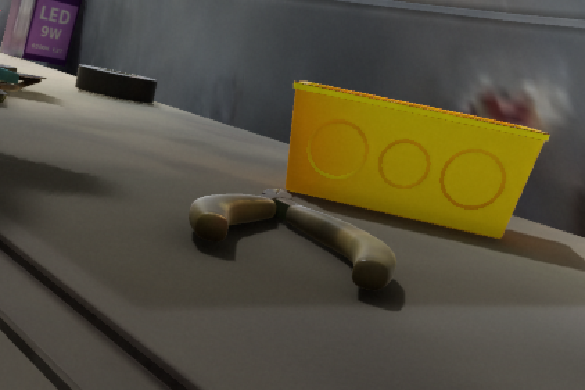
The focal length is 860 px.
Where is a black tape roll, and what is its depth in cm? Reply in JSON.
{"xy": [86, 81], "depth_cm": 69.3}
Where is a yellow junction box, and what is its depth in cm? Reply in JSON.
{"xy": [338, 163], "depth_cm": 36.9}
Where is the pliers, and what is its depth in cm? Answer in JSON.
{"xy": [381, 258], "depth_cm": 22.5}
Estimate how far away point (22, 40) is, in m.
0.97
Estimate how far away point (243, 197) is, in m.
0.28
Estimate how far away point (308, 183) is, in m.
0.38
